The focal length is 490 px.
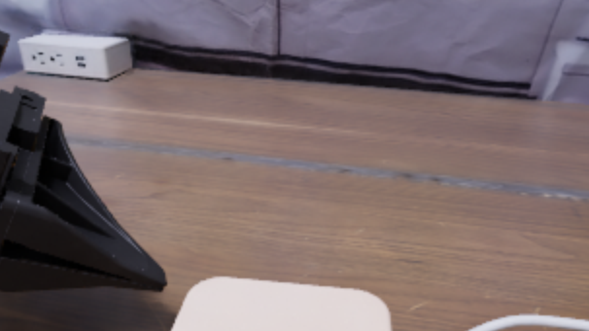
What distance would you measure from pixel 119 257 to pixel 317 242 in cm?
15.7

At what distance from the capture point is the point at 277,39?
70.9 centimetres

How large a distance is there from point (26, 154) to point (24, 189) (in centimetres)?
3.2

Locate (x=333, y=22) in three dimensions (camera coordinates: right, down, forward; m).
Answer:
(0.050, -0.185, 0.680)

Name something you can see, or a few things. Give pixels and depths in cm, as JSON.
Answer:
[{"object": "white box", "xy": [63, 51], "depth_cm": 70.0}]

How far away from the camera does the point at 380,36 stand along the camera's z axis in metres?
0.677

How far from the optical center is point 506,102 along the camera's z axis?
0.664m

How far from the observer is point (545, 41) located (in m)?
0.641

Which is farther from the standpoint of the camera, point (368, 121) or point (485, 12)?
point (485, 12)

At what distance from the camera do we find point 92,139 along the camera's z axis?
1.697 feet

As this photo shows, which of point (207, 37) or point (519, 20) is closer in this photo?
point (519, 20)

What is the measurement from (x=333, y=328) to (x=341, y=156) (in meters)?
0.298

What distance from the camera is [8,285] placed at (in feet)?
0.718

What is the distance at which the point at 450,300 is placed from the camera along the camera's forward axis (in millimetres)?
302

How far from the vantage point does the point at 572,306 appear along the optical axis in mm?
301

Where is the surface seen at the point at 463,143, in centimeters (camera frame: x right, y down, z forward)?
(18.0, -2.1, 53.5)

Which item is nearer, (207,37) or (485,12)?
(485,12)

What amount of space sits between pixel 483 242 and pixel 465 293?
0.217 feet
